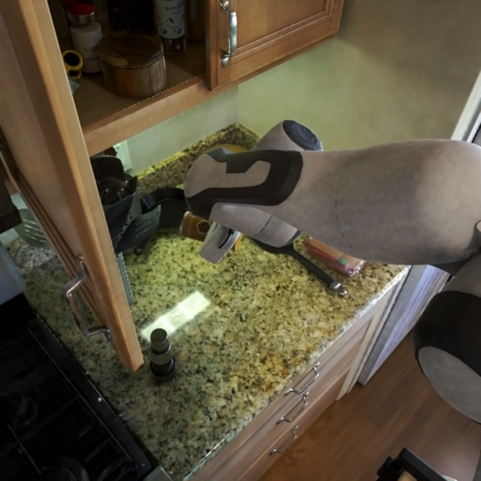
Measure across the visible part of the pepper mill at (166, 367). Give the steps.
Actual span ≈ 5.6 cm
Endpoints: (149, 371), (176, 365)
Span in the image = sqrt((176 - 149)^2 + (371 - 365)^2) = 28 px
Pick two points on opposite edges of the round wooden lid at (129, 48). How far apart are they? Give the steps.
Actual span ≈ 10.4 cm
Endpoints: (97, 48), (162, 48)
Span in the image = 162 - 97 = 65 px
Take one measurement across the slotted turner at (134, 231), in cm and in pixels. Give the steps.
Actual span ≈ 11.4 cm
Endpoints: (116, 245), (160, 212)
Span in the image = sqrt((160 - 116)^2 + (245 - 212)^2) = 55 px
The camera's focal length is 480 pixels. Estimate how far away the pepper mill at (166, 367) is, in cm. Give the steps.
Depth = focal length * actual span / span in the image = 480 * 5.6 / 28 = 96.0 cm
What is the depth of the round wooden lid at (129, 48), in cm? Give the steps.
Depth = focal length * actual span / span in the image = 480 * 10.4 / 65 = 76.8 cm
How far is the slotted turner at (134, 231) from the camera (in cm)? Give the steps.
Depth = focal length * actual span / span in the image = 480 * 11.4 / 55 = 99.5 cm
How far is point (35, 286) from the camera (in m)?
1.15
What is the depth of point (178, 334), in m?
1.07
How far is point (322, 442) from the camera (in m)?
1.81
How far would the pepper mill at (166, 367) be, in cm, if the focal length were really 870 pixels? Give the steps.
Depth = focal length * actual span / span in the image = 870 * 5.6 / 28 = 174.0 cm
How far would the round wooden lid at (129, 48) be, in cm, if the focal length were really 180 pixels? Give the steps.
Depth = focal length * actual span / span in the image = 180 * 10.4 / 65 = 28.8 cm
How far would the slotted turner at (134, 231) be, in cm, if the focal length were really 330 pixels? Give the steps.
Depth = focal length * actual span / span in the image = 330 * 11.4 / 55 = 68.4 cm
